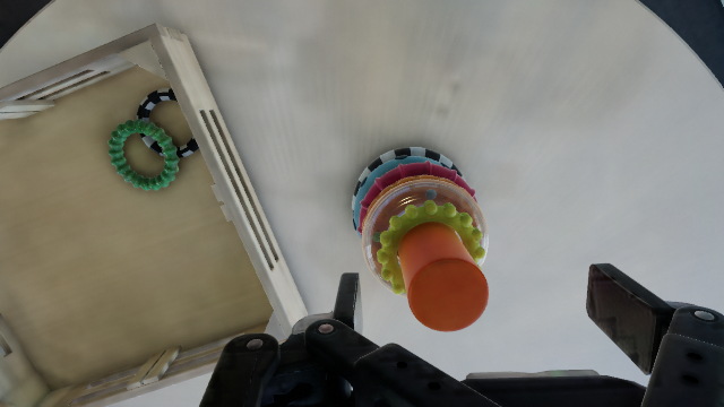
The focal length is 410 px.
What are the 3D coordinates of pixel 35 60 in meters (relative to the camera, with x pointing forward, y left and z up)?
(0.356, 0.286, 0.125)

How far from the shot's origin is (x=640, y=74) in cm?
35.2

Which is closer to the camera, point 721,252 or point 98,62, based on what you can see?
point 98,62

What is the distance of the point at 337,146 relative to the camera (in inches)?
14.60

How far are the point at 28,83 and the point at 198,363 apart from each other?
26.8cm

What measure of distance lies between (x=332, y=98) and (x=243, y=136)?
0.087m

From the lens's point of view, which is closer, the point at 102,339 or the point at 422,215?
the point at 422,215

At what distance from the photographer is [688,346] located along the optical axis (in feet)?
0.289

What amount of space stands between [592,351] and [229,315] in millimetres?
372

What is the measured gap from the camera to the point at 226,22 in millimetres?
347

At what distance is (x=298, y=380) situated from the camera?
0.106 meters

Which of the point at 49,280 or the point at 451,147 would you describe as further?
the point at 49,280

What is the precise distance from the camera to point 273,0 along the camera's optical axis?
1.122 feet

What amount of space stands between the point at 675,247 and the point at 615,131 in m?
0.132

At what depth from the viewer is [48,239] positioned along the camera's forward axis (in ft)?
1.284

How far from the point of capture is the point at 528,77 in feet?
1.162

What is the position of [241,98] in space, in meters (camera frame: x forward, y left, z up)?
(0.362, 0.107, 0.093)
